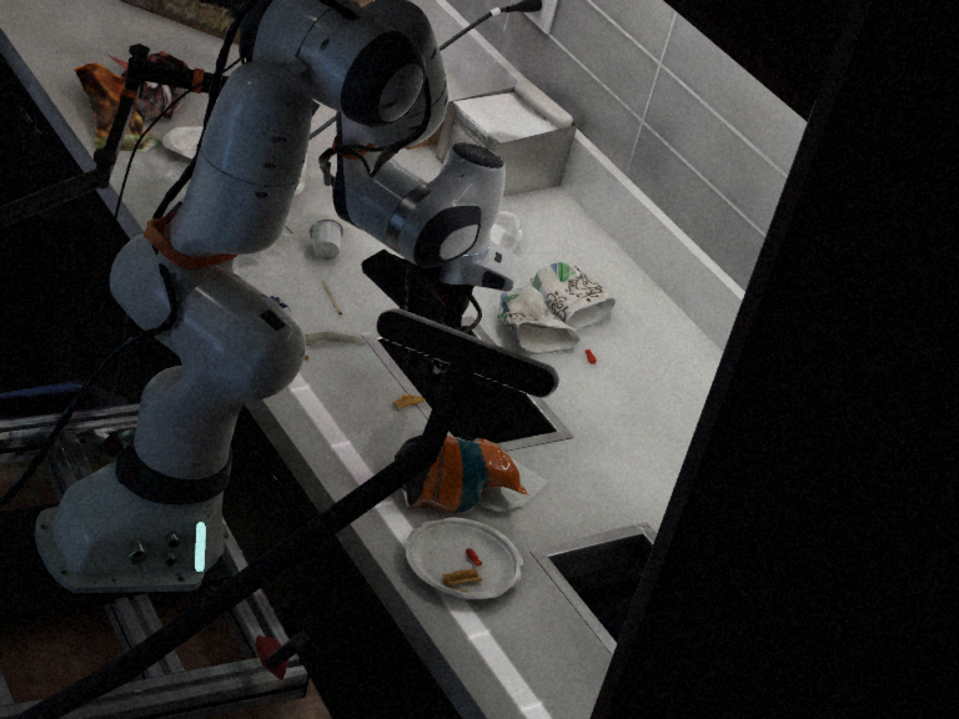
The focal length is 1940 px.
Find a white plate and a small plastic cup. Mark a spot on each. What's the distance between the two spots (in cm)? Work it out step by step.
White plate: pixel (441, 554), depth ≈ 241.4 cm
Small plastic cup: pixel (322, 242), depth ≈ 286.5 cm
Difference across the image ≈ 45.6 cm
Depth difference = 286.5 − 241.4 = 45.1 cm
Distance = √(difference across the image² + depth difference²) = √(45.6² + 45.1²) = 64.1 cm
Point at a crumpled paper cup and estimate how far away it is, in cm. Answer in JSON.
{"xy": [525, 308], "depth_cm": 283.7}
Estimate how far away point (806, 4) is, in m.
2.200
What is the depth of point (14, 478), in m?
2.424
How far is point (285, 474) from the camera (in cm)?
260.9
